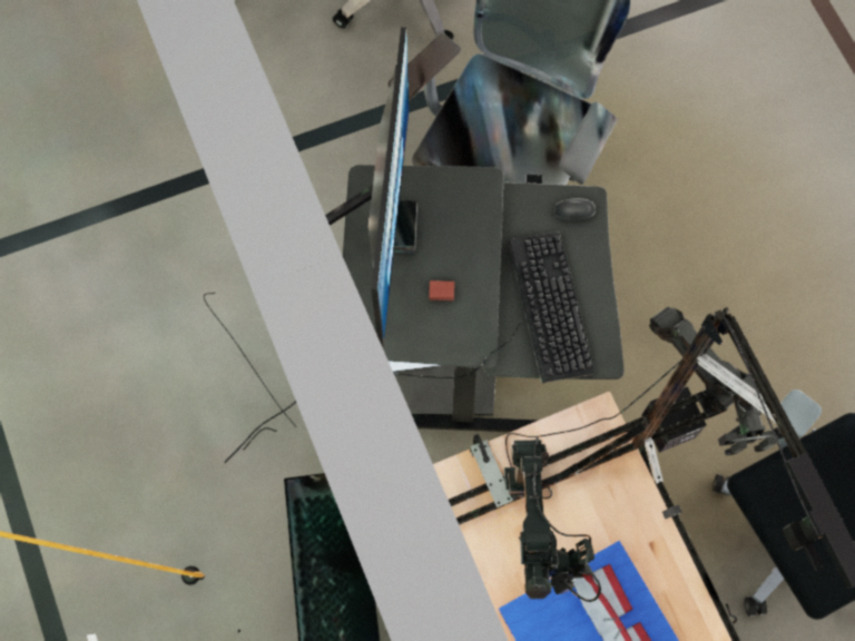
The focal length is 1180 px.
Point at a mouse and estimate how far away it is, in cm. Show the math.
Pixel: (572, 213)
Opposite edges: (554, 209), (595, 209)
Apparent size = 595 - 554 = 41 px
True size ≈ 12.1 cm
Depth = focal length * true size / apparent size = 1180 * 12.1 / 41 = 348.2 cm
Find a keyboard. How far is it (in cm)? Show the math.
Pixel: (542, 257)
Opposite edges: (534, 236), (568, 378)
Apparent size = sqrt((568 - 534)^2 + (378 - 236)^2) = 146 px
True size ≈ 43.4 cm
Depth = focal length * true size / apparent size = 1180 * 43.4 / 146 = 350.8 cm
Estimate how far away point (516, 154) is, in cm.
395.3
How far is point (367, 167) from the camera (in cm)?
346.0
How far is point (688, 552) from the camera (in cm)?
322.1
